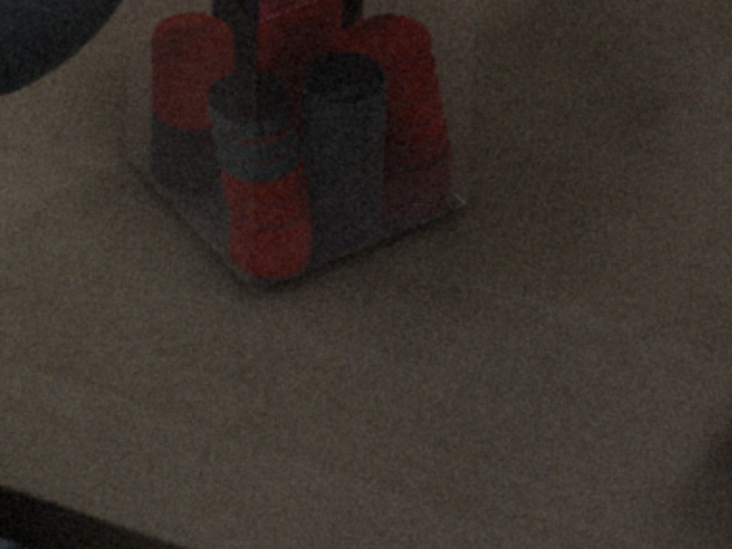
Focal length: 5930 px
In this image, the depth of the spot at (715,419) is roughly 1.9 meters.
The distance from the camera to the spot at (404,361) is 1.9 meters.
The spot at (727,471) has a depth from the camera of 1.9 meters.
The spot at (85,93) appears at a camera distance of 2.0 meters.
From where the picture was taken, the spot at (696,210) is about 1.9 meters away.
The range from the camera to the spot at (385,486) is 1.8 meters.
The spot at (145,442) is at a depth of 1.9 meters.
